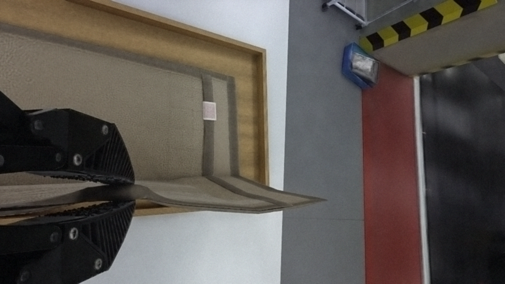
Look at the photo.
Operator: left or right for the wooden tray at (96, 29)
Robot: left
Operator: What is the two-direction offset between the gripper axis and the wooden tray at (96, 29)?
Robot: left by 120 millimeters, up by 194 millimeters
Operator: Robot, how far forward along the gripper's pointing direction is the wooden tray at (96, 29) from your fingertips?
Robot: around 144 millimeters
